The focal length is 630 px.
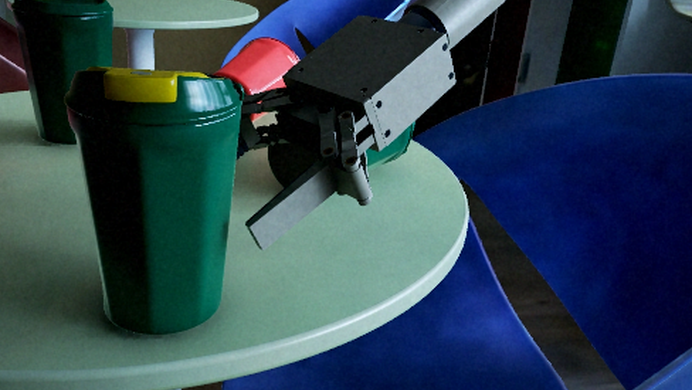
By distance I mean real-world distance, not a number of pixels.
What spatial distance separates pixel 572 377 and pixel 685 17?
1.12m

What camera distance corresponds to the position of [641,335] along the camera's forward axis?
0.72 metres

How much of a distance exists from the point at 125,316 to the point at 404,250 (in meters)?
0.21

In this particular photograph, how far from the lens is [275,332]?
0.36m

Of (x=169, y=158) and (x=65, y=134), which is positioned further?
(x=65, y=134)

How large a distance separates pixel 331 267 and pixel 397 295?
53mm

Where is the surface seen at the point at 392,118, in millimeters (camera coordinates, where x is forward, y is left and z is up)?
(401, -29, 49)

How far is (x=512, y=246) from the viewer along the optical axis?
2044 mm

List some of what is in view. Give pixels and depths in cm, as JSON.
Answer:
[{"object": "green tumbler", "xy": [135, 220], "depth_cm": 31.2}]

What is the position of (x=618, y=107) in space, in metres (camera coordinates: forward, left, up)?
(0.802, -0.347, 0.112)

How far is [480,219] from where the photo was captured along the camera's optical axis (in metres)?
2.22

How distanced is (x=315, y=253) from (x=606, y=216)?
507mm

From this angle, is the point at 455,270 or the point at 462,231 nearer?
the point at 462,231

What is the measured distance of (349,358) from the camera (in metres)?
0.77

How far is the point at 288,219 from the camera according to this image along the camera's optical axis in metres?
0.36

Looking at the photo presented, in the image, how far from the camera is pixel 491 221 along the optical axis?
2.21 meters

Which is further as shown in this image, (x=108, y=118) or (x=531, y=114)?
(x=531, y=114)

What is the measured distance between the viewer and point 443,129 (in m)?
0.91
